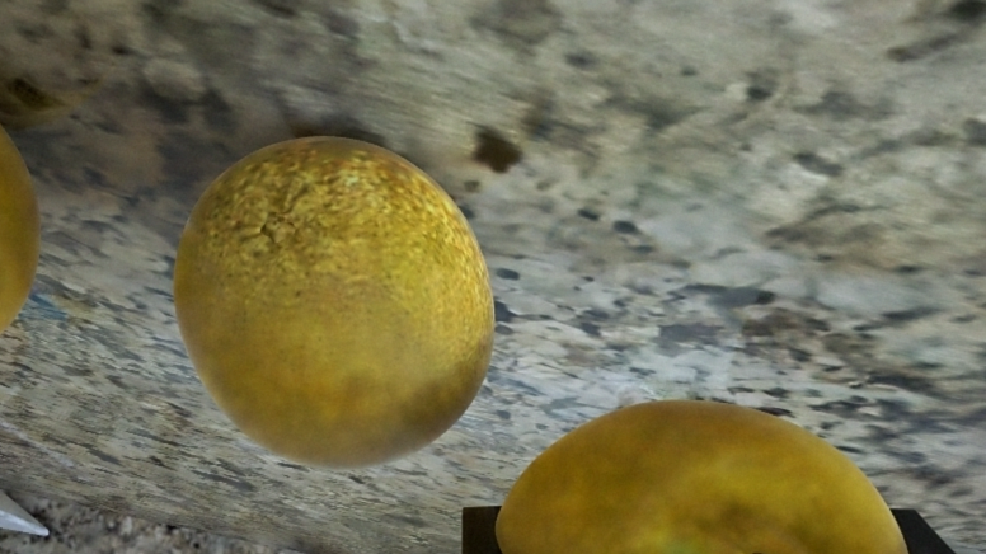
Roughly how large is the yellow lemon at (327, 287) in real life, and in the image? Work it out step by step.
Physical span ≈ 5.5 cm
Opposite edges: (258, 149), (411, 454)
Apparent span = sqrt((411 - 258)^2 + (454 - 149)^2) = 341 px
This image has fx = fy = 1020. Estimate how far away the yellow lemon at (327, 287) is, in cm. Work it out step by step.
Depth = focal length * physical span / apparent span = 1020 * 5.5 / 341 = 16.5 cm
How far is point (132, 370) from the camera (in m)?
0.35
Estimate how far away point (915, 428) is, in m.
0.25
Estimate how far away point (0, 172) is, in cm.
18.3
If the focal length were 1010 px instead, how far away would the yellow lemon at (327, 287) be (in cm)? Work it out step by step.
Depth = focal length * physical span / apparent span = 1010 * 5.5 / 341 = 16.3 cm
